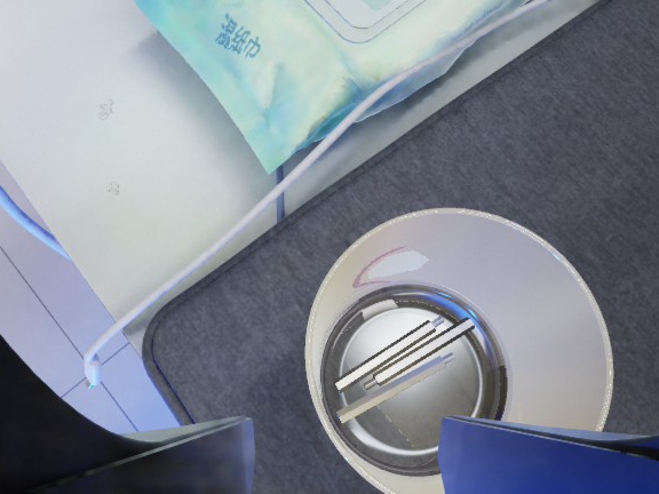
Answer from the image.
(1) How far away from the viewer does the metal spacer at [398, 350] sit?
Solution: approximately 23.0 centimeters
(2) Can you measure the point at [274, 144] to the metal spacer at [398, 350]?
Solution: approximately 10.2 centimeters
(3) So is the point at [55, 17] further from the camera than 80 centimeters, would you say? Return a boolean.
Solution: false
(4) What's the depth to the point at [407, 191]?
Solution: approximately 25.8 centimeters
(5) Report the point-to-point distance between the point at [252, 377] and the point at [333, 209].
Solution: approximately 7.8 centimeters
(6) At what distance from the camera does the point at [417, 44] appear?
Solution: approximately 25.6 centimeters
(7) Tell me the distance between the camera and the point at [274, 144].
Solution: approximately 25.6 centimeters
